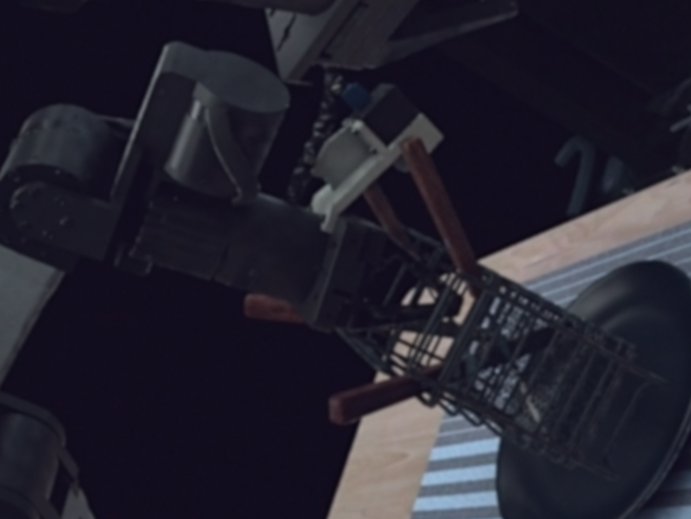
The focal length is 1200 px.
The black wire cutlery basket at (521, 436) appears at a camera distance of 0.70 m.
The black wire cutlery basket at (521, 436) and the knife at (411, 151) are 0.19 m apart.
The scene depth at the knife at (411, 151) is 0.64 m.
Along the camera's viewing axis, the point at (257, 291) is 0.71 m out.
From the viewpoint of this photo, the point at (150, 277) is 2.05 m away.
Comparing the point at (483, 211) and the point at (636, 431), the smaller distance from the camera belongs to the point at (636, 431).
